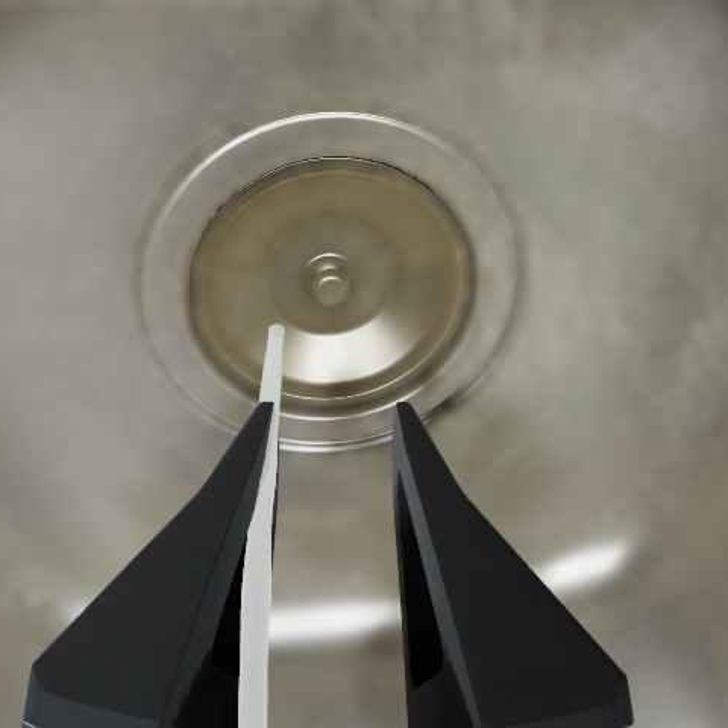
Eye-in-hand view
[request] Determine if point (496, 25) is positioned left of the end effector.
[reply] nope
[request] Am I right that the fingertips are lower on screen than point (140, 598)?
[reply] Nope.
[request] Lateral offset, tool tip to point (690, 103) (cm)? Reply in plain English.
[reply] Laterally, point (690, 103) lies away from the gripper tips by 9.8 centimeters right.
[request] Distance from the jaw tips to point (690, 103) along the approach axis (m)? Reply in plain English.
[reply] Point (690, 103) lies ahead of the gripper tips, along the gripper axis, by 0.047 meters.
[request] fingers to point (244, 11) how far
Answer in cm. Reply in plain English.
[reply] Measured at the fingertips, my distance to point (244, 11) is 9.5 centimeters.
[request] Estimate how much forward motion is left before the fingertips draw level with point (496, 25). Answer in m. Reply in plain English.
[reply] Measured along the approach axis, the fingertips are short of point (496, 25) by 0.046 meters.
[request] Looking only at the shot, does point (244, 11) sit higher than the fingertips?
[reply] Yep.
